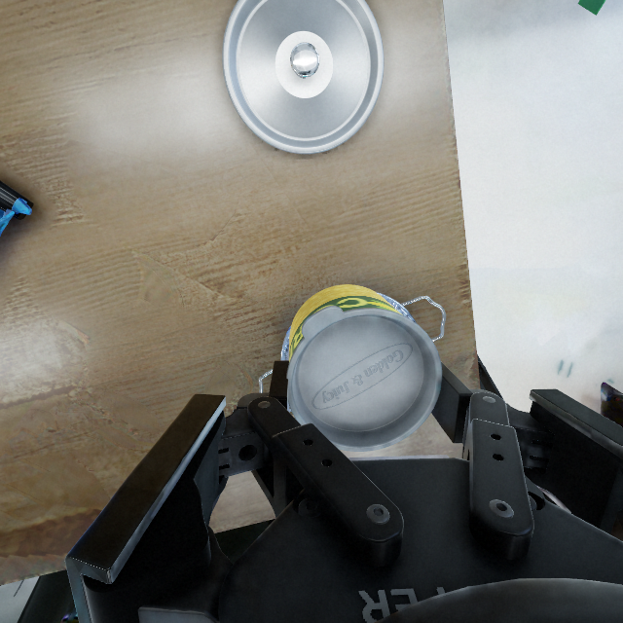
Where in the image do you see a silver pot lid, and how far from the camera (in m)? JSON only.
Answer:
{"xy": [307, 91], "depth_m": 0.211}

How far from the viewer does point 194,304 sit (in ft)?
0.814

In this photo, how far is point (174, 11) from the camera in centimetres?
19.8

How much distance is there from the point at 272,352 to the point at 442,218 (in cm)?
15.9

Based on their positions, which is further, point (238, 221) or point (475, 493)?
point (238, 221)

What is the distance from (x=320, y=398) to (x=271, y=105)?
0.595 feet

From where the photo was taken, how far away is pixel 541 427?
0.113m

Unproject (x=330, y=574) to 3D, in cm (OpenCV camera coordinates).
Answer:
(0.3, 4.8, 6.3)

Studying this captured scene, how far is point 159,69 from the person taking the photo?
8.11 inches

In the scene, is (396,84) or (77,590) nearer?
(77,590)

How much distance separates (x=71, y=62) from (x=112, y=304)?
0.487 ft

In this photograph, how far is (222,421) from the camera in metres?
0.107

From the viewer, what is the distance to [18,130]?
21.0 cm

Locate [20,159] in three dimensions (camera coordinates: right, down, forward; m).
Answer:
(-0.183, -0.096, 0.214)

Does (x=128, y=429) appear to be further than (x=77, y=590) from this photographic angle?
Yes

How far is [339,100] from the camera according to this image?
8.47 inches

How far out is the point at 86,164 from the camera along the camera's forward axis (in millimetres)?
218

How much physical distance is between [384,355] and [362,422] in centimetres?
3.4
